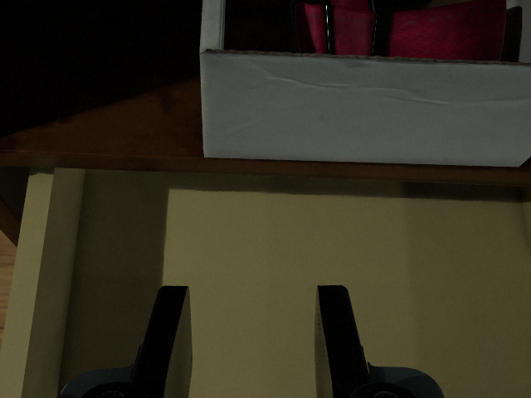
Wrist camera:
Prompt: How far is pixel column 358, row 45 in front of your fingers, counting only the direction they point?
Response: 13.0cm

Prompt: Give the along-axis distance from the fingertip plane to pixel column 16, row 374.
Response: 11.2cm

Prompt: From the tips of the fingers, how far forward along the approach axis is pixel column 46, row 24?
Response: 18.7cm

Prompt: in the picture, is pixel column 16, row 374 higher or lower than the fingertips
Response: lower

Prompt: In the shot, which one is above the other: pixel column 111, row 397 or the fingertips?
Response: the fingertips

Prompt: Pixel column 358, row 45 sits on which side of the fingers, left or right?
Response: right

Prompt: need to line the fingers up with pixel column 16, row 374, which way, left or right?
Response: left

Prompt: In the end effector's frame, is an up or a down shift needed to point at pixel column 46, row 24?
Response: up

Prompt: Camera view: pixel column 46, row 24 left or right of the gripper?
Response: left

